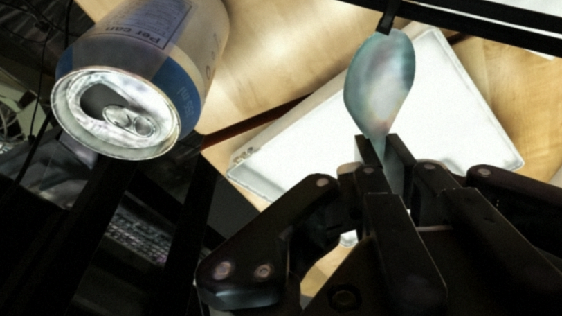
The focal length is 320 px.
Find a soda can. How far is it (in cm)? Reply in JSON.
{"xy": [129, 77], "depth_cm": 13.7}
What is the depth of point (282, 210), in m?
0.100
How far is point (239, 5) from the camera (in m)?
0.237
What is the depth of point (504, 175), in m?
0.113
